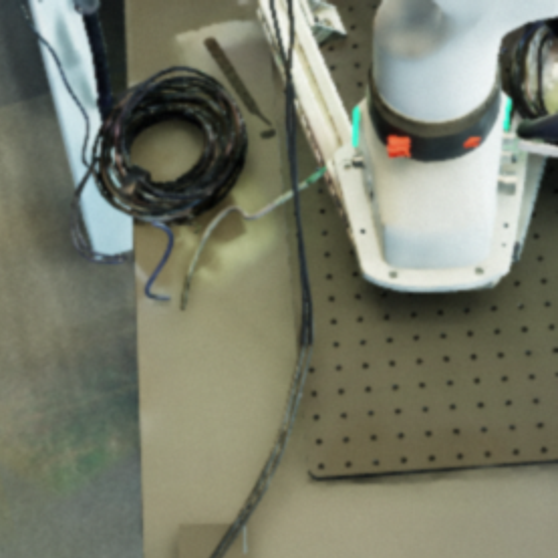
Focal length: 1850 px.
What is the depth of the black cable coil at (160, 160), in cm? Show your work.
Actual span ≈ 16.9 cm
Opposite edges: (114, 207), (229, 92)
Span in pixels = √((229 − 114)² + (207 − 92)²) = 163 px
Depth = focal length × actual span ÷ span in pixels = 1850 × 16.9 ÷ 163 = 191.8 cm
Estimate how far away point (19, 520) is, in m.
2.567
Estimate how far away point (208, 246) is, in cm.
188.5
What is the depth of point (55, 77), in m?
2.364
